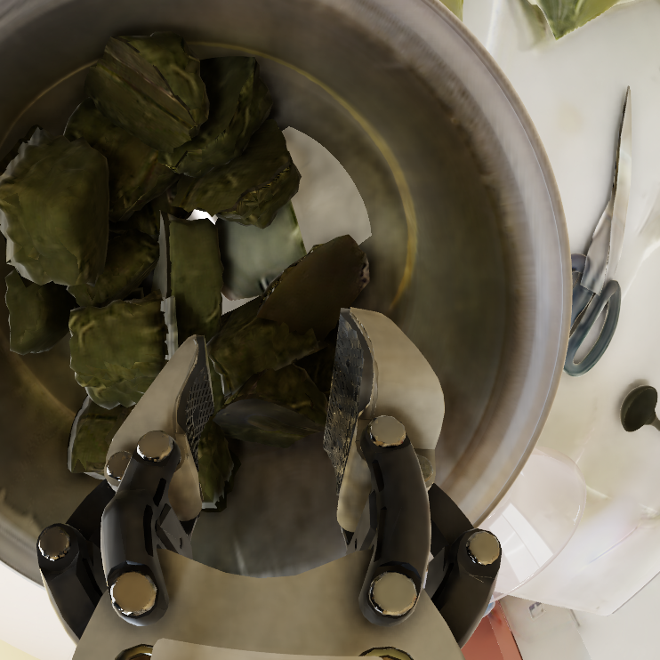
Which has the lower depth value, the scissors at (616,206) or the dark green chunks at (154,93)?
the dark green chunks
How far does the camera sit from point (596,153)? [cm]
21.2 cm
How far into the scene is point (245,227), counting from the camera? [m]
0.191 m
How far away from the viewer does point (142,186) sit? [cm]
15.4 cm
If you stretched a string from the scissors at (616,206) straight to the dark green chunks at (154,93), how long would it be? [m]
0.258 m
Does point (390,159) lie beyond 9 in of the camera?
no
